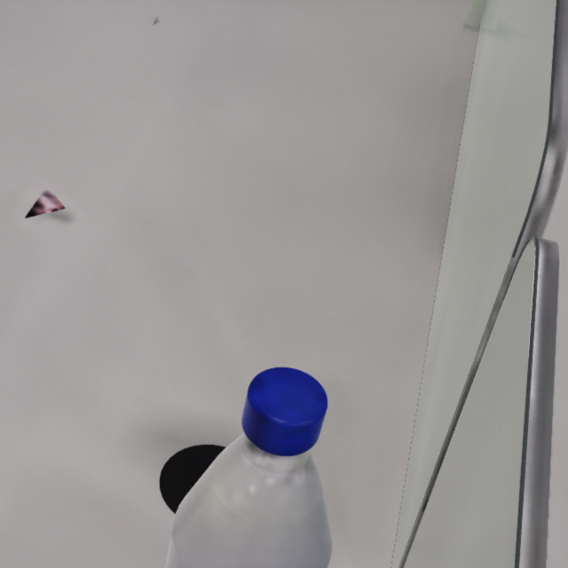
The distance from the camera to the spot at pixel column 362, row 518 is 747 millimetres.
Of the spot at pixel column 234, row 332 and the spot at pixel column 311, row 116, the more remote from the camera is the spot at pixel column 311, row 116.
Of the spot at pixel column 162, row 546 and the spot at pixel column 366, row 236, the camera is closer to the spot at pixel column 162, row 546.
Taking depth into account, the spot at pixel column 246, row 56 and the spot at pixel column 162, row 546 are 530 millimetres apart.
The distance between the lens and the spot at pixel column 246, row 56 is 1110 millimetres.
